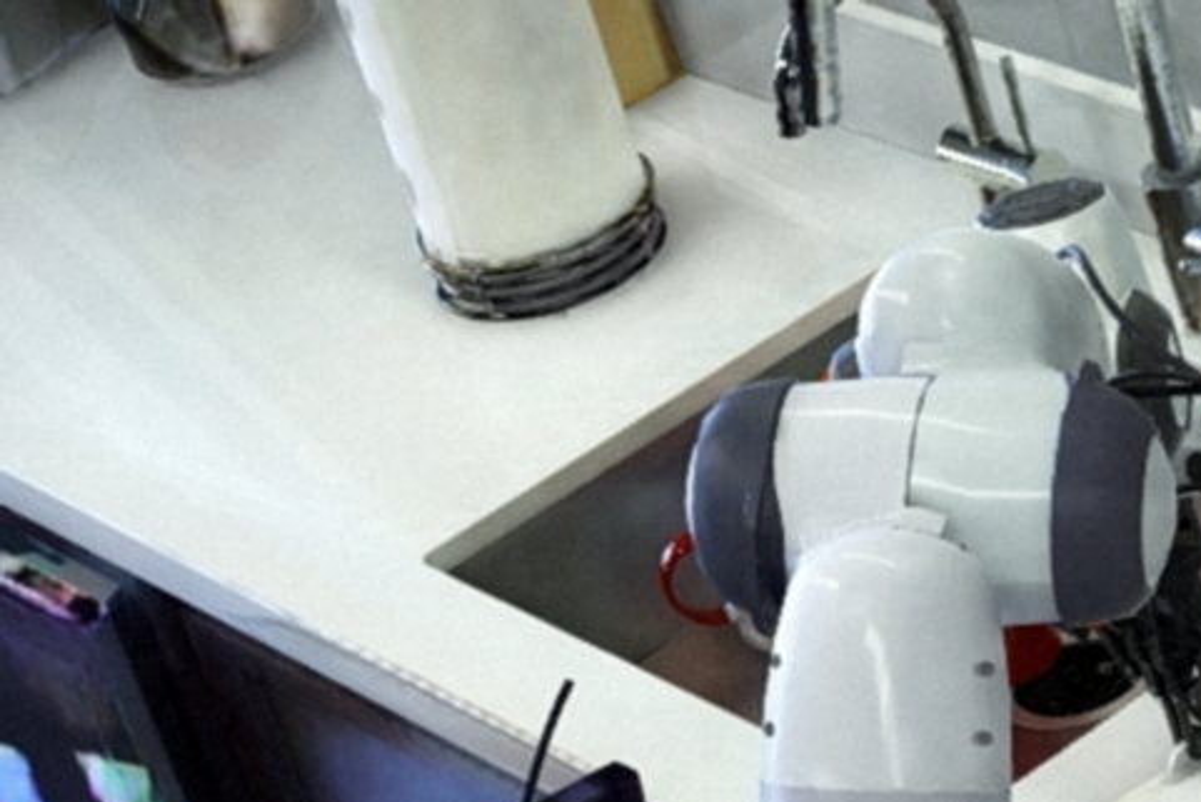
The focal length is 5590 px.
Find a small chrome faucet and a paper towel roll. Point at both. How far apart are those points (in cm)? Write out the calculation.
Small chrome faucet: at (962, 141), depth ≈ 366.0 cm
Paper towel roll: at (520, 176), depth ≈ 373.1 cm
Gap across the image ≈ 29.5 cm
Depth gap = 373.1 - 366.0 = 7.1 cm
Straight-line distance = sqrt(gap across the image^2 + depth gap^2) = sqrt(29.5^2 + 7.1^2) = 30.3 cm
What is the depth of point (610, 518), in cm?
364.3
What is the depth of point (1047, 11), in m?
3.639
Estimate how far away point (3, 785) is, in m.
4.054
